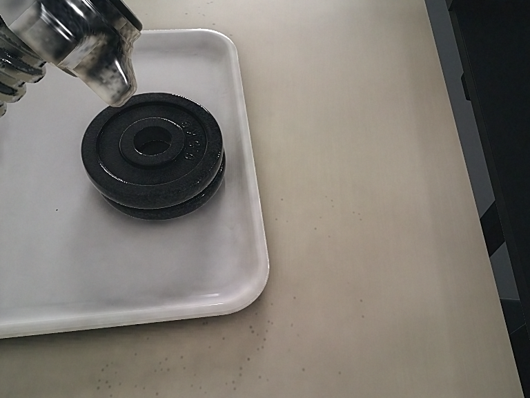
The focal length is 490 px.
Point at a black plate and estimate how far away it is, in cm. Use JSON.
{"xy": [124, 162], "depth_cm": 32.3}
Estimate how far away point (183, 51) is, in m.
0.428
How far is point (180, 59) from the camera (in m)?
0.422
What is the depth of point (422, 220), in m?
0.349
